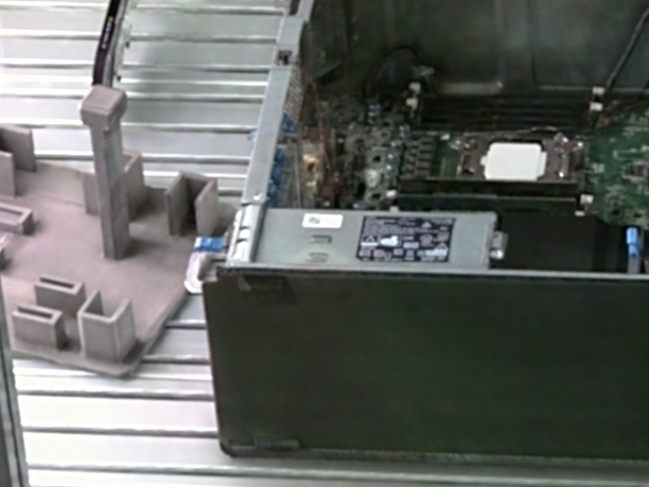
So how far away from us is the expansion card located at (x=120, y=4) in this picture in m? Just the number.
3.24
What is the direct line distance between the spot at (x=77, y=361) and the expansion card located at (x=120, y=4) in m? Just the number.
0.35
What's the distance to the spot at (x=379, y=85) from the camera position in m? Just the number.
3.21
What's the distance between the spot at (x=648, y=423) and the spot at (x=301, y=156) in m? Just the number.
0.35
